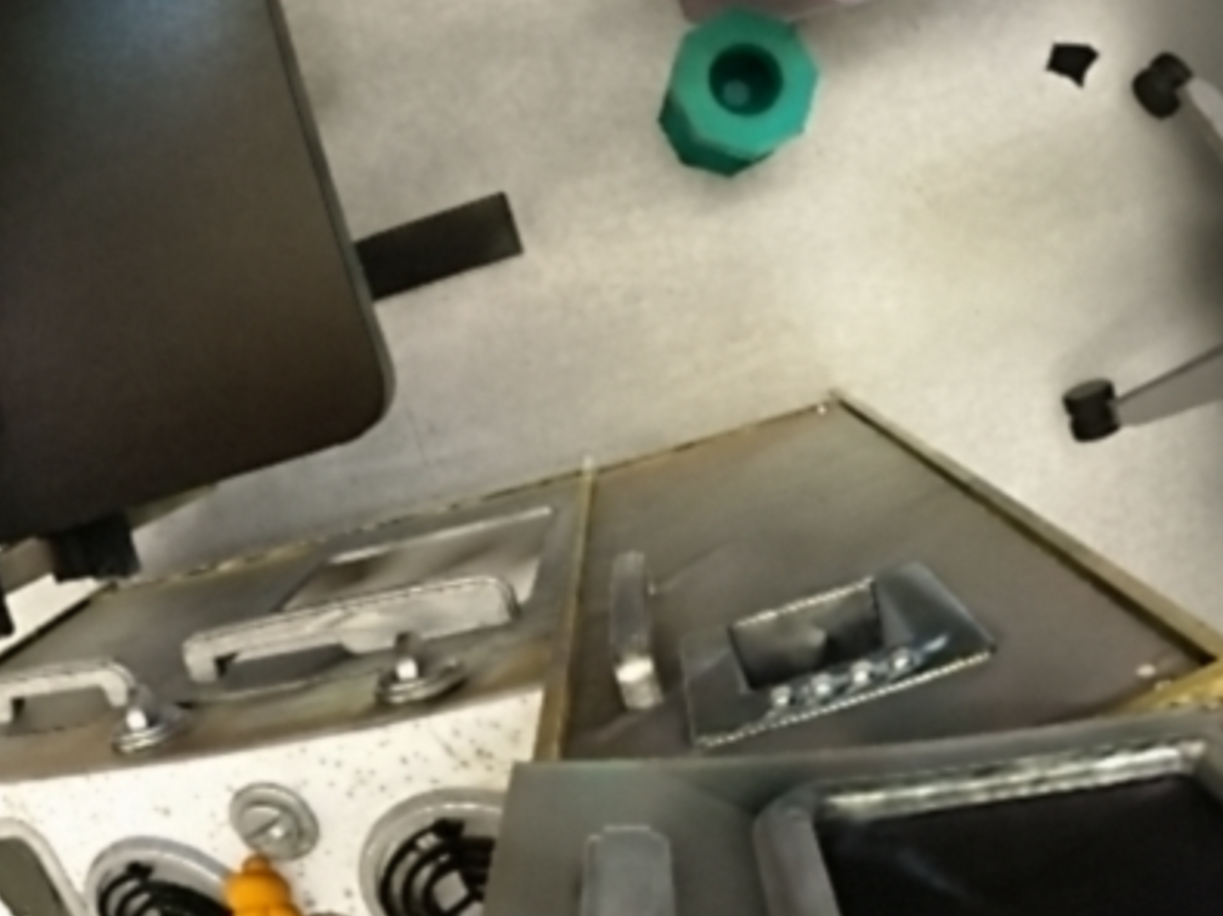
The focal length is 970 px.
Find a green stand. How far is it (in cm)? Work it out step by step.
Pixel: (729, 85)
Edges: (669, 73), (807, 115)
Apparent size = √((807 - 669)² + (115 - 73)²) = 144 px
Real size ≈ 12.3 cm
Depth = focal length × real size / apparent size = 970 × 12.3 / 144 = 82.9 cm
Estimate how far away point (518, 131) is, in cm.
100.9
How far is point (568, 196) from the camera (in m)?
1.015
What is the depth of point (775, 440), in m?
0.896
